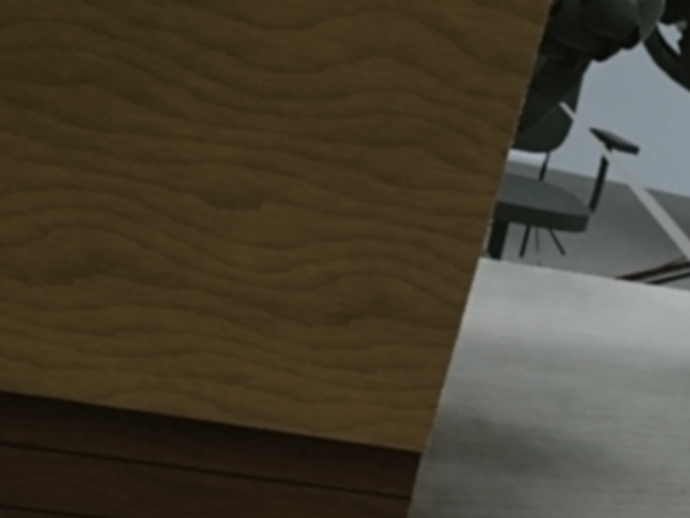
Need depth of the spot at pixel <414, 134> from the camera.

16.4cm

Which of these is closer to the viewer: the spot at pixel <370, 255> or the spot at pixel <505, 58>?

The spot at pixel <505, 58>

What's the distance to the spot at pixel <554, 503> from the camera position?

31.0cm

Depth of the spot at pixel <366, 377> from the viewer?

20.1cm

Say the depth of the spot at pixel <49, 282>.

19.8cm

